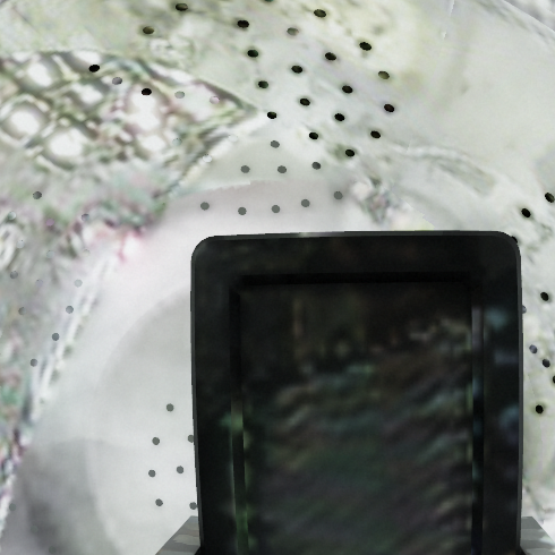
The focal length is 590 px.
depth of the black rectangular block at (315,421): 9.0 centimeters
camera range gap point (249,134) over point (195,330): 6.5 centimeters
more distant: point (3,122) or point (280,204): point (280,204)
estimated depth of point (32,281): 17.4 centimeters
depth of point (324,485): 8.8 centimeters
